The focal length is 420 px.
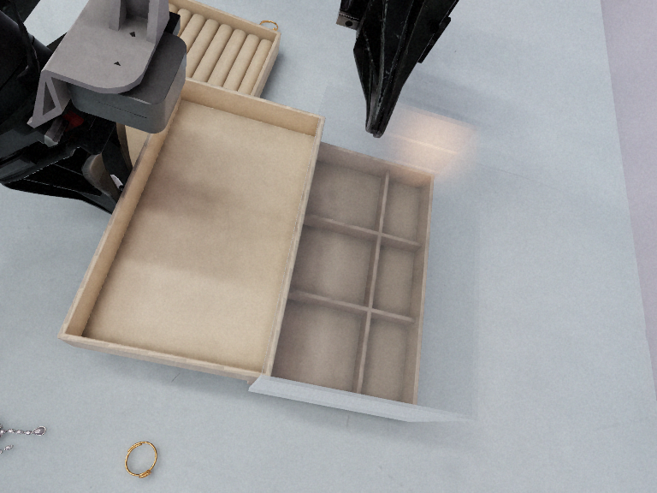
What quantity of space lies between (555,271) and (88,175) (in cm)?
43.8

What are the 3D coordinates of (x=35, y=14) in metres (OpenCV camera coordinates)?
(-0.296, -0.234, 0.421)

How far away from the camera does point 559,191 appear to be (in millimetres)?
492

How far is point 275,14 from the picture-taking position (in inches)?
19.60

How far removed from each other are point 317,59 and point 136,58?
34.5 cm

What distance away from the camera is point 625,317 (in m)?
0.443

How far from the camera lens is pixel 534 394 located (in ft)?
1.265

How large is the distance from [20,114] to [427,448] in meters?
0.357

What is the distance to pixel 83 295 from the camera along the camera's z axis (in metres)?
0.267

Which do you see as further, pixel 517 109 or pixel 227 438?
pixel 517 109

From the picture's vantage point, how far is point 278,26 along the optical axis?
19.34 inches

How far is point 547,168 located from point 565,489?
34.1cm

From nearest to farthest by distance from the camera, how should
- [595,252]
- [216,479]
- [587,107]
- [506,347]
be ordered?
[216,479], [506,347], [595,252], [587,107]

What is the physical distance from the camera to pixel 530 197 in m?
0.478

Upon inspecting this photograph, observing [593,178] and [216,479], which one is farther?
[593,178]

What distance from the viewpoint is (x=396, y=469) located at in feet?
1.095

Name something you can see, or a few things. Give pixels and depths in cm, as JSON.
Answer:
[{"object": "beige jewelry box", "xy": [416, 191], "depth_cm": 31.3}]

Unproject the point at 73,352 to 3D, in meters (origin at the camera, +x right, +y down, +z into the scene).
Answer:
(-0.192, 0.080, 0.314)
